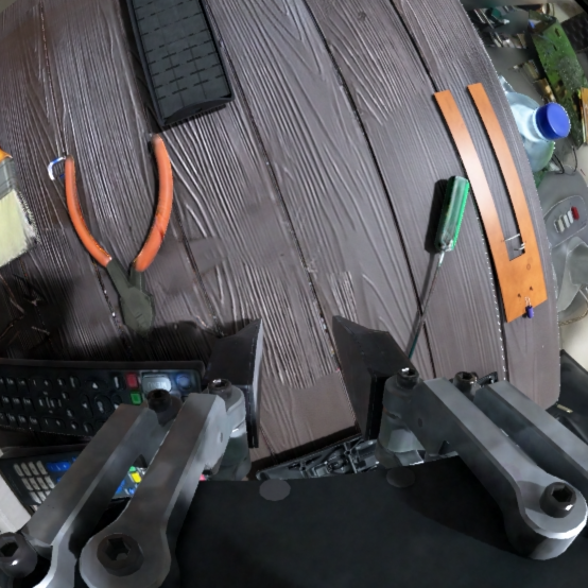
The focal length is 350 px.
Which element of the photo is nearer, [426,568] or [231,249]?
[426,568]

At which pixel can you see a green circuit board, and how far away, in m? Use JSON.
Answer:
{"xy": [554, 58], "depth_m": 0.429}

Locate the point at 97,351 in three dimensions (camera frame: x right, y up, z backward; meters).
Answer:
(-0.120, -0.036, -0.187)

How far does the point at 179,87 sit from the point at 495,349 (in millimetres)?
249

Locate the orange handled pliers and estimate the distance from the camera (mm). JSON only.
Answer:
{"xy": [134, 294], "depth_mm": 176}

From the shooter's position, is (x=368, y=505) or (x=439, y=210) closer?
(x=368, y=505)

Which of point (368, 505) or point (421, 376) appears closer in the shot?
point (368, 505)

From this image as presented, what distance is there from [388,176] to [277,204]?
0.209 ft

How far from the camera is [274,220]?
0.592 feet

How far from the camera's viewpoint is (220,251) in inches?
7.15

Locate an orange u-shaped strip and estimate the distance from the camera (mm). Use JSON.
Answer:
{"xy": [530, 287], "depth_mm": 195}

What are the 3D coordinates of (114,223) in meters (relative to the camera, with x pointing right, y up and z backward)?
(-0.101, 0.040, -0.175)

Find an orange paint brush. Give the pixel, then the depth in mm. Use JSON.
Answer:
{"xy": [6, 209], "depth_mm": 159}

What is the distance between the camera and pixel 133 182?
0.172m

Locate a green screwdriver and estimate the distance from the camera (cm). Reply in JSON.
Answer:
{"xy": [453, 200], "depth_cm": 17.2}

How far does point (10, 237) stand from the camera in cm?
16.2

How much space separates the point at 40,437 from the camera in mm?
195

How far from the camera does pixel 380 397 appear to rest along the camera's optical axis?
8.2 centimetres

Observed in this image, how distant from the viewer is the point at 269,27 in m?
0.160

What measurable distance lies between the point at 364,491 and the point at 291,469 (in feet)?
0.559

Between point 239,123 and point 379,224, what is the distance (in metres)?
0.094

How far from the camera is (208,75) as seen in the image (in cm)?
15.7
